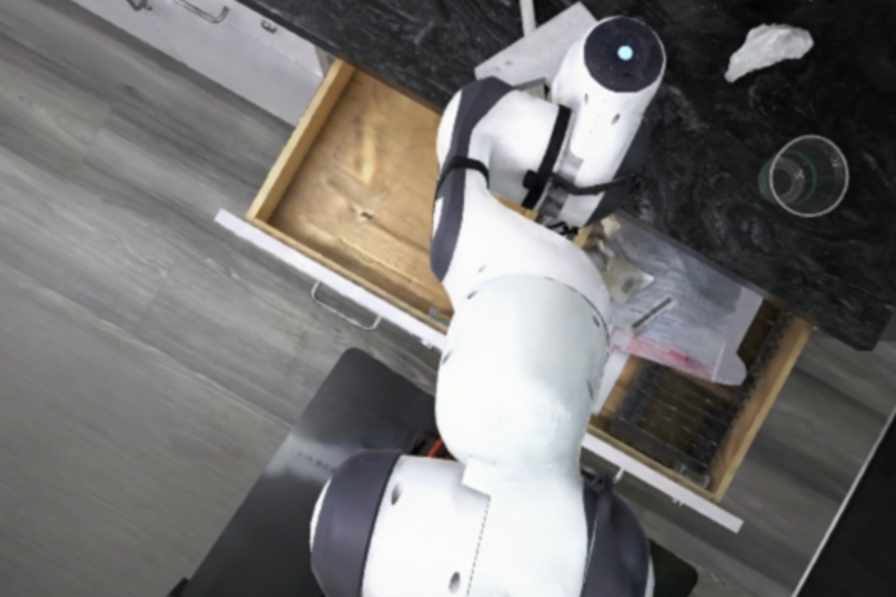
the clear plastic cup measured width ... 9.8cm.
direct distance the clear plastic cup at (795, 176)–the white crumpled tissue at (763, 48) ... 16.8cm.
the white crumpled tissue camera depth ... 106.0cm.
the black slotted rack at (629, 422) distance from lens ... 123.5cm.
